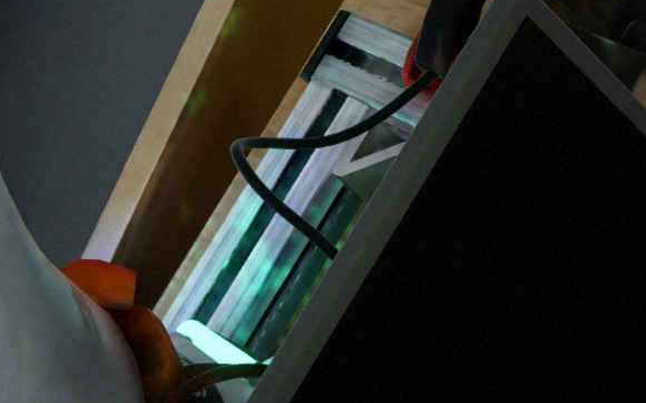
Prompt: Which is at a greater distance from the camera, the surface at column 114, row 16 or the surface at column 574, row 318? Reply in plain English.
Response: Comparing the surface at column 114, row 16 with the surface at column 574, row 318, the object at greater depth is the surface at column 114, row 16.

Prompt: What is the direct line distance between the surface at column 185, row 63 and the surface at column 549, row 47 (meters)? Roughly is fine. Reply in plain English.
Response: The straight-line distance between the surface at column 185, row 63 and the surface at column 549, row 47 is 0.6 m.

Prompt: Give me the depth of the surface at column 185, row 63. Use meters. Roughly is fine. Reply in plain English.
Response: The photo places the surface at column 185, row 63 at a depth of 1.7 m.

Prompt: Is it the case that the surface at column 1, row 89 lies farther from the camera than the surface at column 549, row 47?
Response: yes

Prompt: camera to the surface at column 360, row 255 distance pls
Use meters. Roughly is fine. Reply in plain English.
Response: By my estimate, the surface at column 360, row 255 is 1.0 m from the camera.

